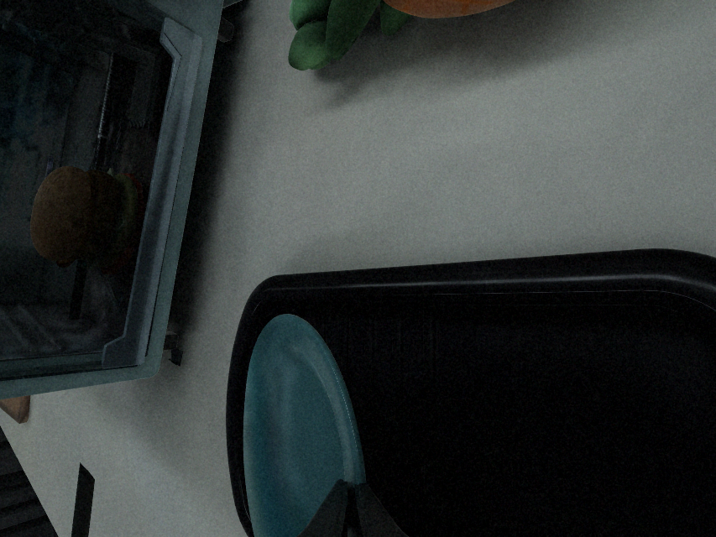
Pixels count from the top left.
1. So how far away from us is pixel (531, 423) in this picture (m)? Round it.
The camera is 0.15 meters from pixel (531, 423).
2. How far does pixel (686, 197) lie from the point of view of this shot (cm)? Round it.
13 centimeters or so.
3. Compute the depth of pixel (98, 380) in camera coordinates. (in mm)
252 millimeters, roughly.
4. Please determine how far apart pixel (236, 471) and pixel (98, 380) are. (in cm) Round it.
It's about 12 centimeters.
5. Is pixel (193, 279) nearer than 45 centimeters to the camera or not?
yes
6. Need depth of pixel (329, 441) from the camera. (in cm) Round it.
Roughly 12 centimeters.
